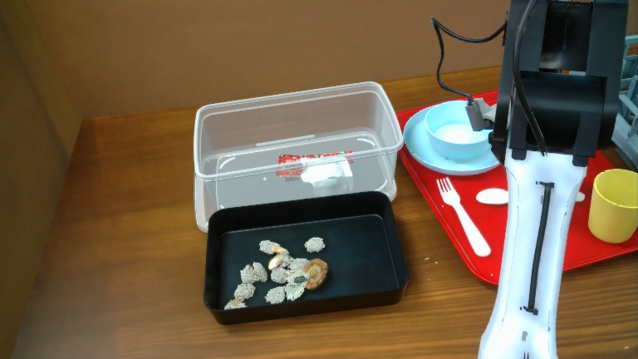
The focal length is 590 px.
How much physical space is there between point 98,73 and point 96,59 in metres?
0.03

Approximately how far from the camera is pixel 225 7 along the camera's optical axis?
1050 mm

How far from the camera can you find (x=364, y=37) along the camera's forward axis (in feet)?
3.68

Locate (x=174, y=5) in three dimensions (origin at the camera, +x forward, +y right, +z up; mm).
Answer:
(1036, -256, 308)

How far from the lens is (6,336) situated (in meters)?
0.77

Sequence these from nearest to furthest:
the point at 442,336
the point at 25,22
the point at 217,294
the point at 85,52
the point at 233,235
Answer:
the point at 442,336 → the point at 217,294 → the point at 233,235 → the point at 25,22 → the point at 85,52

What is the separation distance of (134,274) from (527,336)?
57.7 centimetres

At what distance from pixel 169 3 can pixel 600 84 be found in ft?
2.57

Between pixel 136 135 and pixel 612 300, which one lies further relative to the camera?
pixel 136 135

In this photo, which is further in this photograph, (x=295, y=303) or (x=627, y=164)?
(x=627, y=164)

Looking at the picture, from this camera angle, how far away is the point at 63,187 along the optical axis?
1.01m

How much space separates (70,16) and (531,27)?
0.83 m

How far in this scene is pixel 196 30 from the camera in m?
1.07

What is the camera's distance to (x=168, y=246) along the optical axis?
893 mm

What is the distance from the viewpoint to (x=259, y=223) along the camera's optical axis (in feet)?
2.94

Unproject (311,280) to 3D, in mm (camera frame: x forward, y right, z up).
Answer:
(807, -10, -139)

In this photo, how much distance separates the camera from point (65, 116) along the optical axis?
1.08 meters
